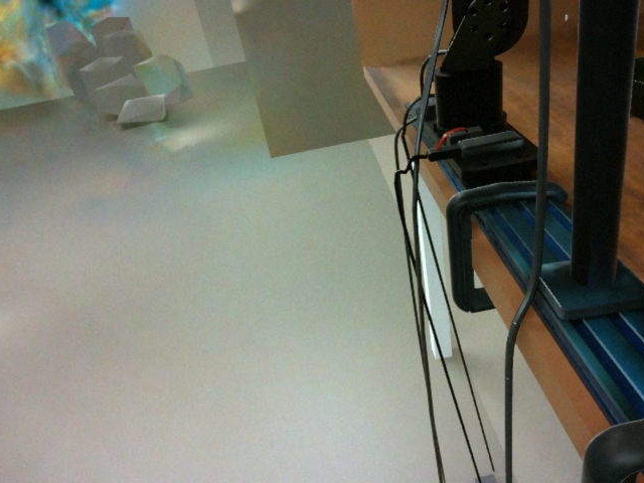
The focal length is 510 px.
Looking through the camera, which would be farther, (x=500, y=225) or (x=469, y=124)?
(x=469, y=124)

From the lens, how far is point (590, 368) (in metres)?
0.25

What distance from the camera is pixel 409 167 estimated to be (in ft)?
1.43

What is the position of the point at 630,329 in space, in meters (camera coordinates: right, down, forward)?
(0.166, 0.047, 0.268)

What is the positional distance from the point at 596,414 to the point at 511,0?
1.048 ft

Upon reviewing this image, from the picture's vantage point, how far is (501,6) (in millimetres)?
406

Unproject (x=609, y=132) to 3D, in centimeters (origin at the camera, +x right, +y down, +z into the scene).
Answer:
(13.5, -5.1, 23.4)

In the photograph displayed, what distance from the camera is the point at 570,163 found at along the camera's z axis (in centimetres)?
47.6

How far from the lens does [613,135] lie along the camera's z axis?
23.4 centimetres

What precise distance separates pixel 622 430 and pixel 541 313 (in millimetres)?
118

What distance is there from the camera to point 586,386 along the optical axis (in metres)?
0.26

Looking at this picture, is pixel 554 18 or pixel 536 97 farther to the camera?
pixel 554 18

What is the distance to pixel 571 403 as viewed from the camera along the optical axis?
0.825 ft

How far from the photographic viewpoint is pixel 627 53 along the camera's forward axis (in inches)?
8.51

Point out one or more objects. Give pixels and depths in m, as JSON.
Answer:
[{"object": "black cable", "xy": [538, 214], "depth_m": 0.283}]

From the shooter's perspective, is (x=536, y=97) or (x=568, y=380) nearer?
(x=568, y=380)

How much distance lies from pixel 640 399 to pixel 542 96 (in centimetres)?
15.3

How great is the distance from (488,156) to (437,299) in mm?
819
